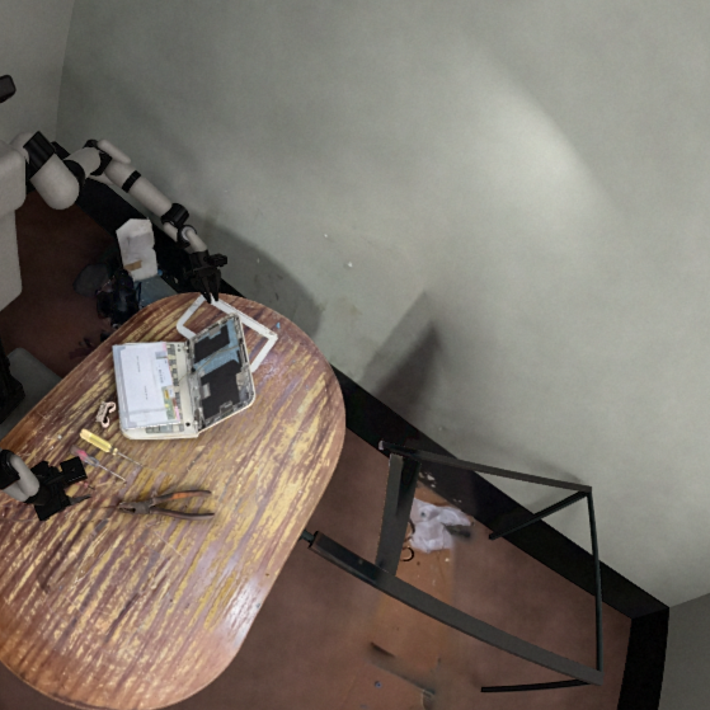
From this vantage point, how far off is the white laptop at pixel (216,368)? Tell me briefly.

41.2 inches.

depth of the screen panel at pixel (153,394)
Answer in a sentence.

The screen panel at pixel (153,394) sits about 39.6 inches away.

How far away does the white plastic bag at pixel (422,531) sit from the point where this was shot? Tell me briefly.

Roughly 77.9 inches from the viewpoint.

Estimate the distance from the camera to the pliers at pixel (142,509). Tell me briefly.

33.6 inches.

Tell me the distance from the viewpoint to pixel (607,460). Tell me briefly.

Maybe 63.4 inches.

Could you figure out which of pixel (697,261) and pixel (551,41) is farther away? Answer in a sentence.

The farther one is pixel (697,261).

